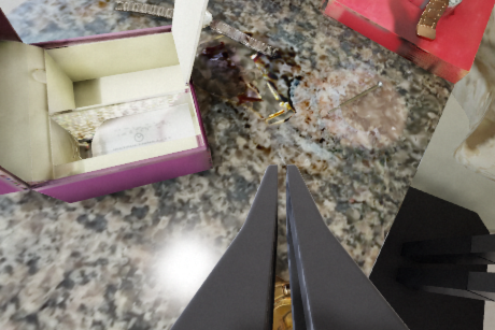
the red flat box at (390, 3) lateral offset from the jaws - Right: 0.119 metres.
forward gap from fingertips along the gripper's axis to the red flat box at (390, 3) - 0.264 metres.
sideways alignment to the spot at pixel (128, 245) - Left: 0.111 metres.
sideways move to the spot at pixel (260, 20) - Left: 0.017 metres.
